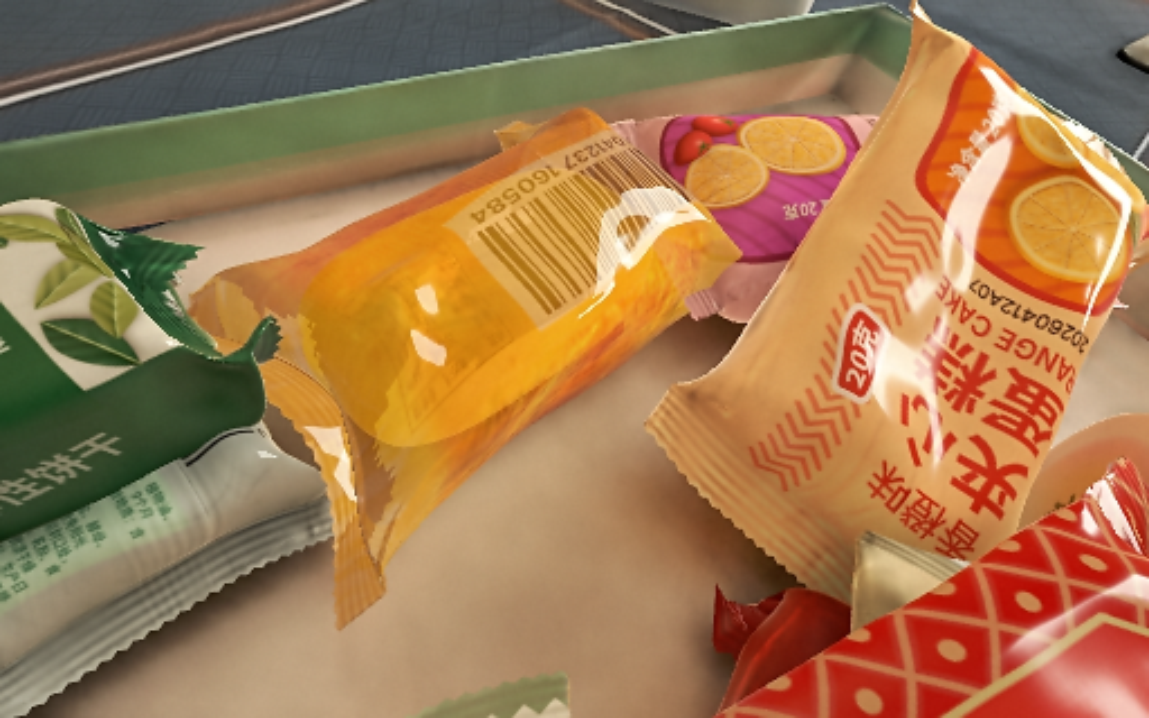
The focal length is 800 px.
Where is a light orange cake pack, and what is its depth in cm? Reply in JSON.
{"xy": [941, 416], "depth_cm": 12.0}
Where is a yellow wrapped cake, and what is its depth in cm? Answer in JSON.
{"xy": [537, 261], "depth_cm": 13.2}
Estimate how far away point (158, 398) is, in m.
0.108
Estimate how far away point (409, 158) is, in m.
0.203
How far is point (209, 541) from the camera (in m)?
0.120
